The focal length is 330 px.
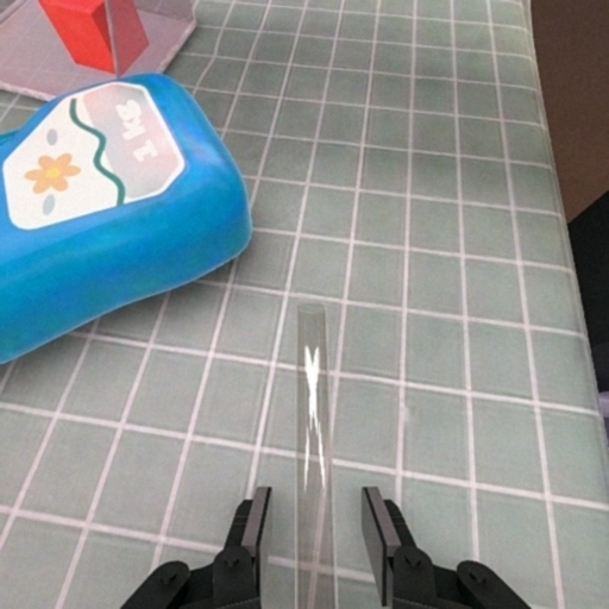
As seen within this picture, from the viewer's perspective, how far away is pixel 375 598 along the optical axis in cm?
15.3

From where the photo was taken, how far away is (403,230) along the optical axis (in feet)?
0.769

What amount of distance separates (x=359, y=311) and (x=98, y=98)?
0.628ft

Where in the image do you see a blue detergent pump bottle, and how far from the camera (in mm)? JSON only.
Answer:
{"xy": [127, 227], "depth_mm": 151}

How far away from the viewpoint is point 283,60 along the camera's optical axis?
310 mm

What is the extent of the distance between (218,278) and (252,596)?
0.166m

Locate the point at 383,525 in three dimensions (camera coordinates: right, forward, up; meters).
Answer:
(0.030, 0.123, -0.083)

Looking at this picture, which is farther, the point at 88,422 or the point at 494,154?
the point at 494,154

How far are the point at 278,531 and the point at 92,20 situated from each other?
0.380 m

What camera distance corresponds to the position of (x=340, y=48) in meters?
0.317

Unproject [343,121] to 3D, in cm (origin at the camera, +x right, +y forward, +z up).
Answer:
(3.3, 27.7, 15.5)

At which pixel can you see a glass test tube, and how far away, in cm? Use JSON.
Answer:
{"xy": [309, 362], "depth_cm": 17.7}

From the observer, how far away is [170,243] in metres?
0.161

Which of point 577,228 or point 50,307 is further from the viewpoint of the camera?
point 577,228

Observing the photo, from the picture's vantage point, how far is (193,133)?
0.556ft

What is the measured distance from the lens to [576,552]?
6.31 inches

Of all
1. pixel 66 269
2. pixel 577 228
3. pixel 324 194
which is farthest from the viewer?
pixel 577 228

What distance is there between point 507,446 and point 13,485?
26.4 centimetres

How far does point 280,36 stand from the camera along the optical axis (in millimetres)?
324
